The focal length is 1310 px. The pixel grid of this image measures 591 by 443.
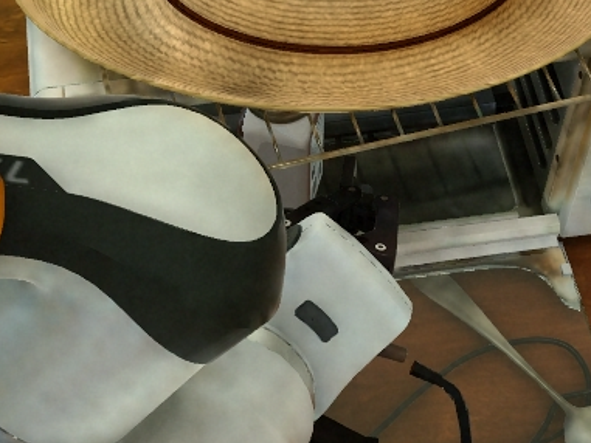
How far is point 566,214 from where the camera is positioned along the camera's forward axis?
0.794 metres

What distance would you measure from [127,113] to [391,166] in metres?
0.408

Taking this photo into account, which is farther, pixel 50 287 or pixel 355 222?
pixel 355 222

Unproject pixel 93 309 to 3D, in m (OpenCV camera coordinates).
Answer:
(-0.066, 0.028, 0.427)

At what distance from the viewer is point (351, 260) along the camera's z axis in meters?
0.559

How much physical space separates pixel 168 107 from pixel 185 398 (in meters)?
0.123

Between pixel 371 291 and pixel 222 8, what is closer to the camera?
pixel 371 291

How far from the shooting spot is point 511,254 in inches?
31.59

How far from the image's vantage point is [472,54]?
25.47 inches

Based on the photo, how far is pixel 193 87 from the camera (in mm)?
616

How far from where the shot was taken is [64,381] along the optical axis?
44.9cm

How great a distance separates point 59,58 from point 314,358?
20.9cm

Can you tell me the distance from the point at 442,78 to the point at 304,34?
73mm

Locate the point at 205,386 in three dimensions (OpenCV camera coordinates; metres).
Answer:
(-0.036, 0.066, 0.526)

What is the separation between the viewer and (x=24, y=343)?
1.458ft

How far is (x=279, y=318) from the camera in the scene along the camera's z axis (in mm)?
564

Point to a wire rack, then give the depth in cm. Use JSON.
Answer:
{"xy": [427, 132], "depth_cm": 62.6}

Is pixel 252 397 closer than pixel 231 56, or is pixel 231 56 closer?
pixel 252 397
